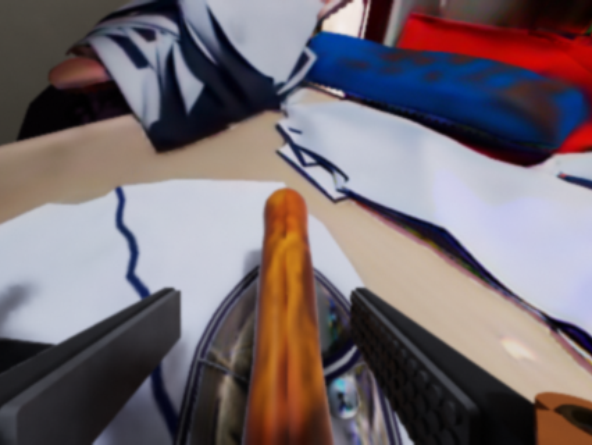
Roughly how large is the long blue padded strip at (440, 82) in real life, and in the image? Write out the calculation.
Real size ≈ 51.2 cm
Edges: (307, 42), (575, 123)
Size in the image = √((575 − 307)² + (123 − 42)²) = 280 px
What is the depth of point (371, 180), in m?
0.31
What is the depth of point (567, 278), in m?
0.23
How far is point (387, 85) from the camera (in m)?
0.47
